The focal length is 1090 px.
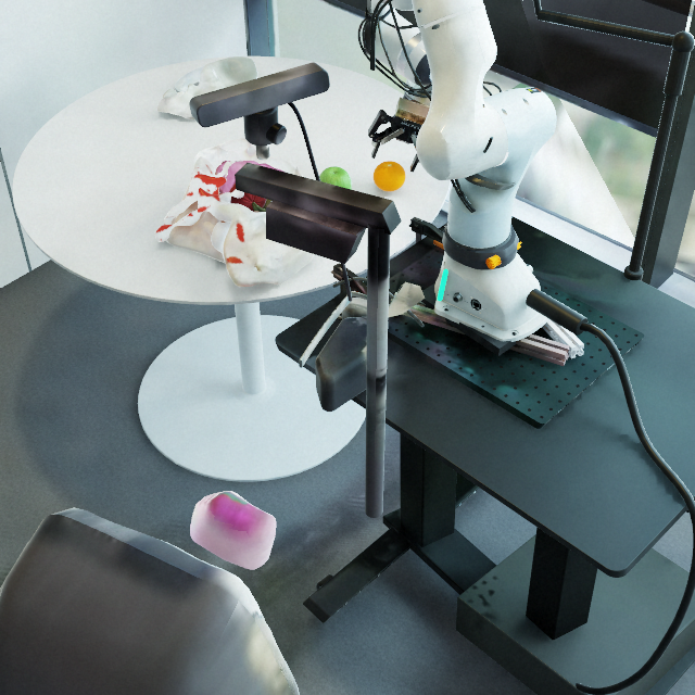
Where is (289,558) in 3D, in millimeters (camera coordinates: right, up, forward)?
(-141, -513, 2648)

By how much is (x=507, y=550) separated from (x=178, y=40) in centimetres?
193.9

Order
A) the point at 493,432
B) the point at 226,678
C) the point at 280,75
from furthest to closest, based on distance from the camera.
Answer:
1. the point at 493,432
2. the point at 280,75
3. the point at 226,678

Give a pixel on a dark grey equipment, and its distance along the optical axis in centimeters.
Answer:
(339, 373), 179.9 centimeters

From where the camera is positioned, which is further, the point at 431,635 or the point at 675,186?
the point at 675,186

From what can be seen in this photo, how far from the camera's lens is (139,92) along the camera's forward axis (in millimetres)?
2775

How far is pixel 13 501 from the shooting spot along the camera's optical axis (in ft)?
9.13

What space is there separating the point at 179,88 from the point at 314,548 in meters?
1.21

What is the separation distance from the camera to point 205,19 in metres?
3.55

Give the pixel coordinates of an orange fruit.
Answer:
(384, 178)

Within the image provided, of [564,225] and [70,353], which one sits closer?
[70,353]

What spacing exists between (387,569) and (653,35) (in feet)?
4.50

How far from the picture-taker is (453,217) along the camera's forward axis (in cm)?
187.0

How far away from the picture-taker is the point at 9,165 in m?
3.22

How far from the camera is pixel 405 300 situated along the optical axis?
6.166ft

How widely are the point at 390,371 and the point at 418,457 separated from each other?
480 mm

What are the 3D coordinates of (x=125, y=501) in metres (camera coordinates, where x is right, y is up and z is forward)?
(-0.567, -0.392, 2.781)

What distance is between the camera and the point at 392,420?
5.999 feet

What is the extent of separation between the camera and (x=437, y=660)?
2441 mm
